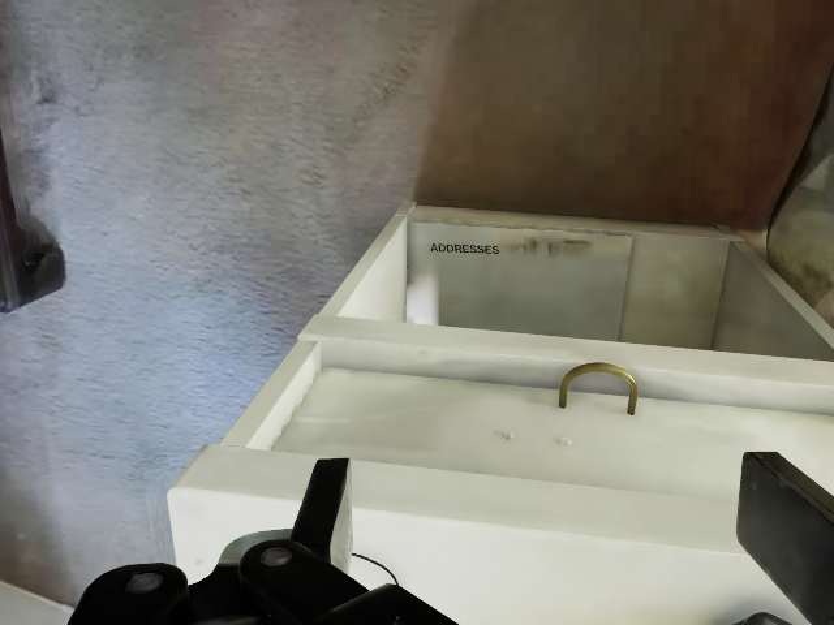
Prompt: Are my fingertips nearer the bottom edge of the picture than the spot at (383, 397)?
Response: yes

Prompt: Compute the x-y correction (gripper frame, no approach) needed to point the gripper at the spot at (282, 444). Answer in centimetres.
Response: 11.0 centimetres left / 10.5 centimetres down

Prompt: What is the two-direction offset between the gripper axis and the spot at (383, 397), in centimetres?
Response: 4.8 centimetres left / 9.6 centimetres down

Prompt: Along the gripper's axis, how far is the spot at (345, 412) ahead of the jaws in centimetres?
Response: 30.1 centimetres

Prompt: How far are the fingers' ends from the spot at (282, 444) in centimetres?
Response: 30.1 centimetres

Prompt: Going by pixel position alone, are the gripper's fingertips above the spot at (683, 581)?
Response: yes

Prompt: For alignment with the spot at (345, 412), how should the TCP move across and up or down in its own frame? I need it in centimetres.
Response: 7.3 centimetres left / 9.9 centimetres down

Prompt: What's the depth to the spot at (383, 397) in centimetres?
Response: 50.3 centimetres

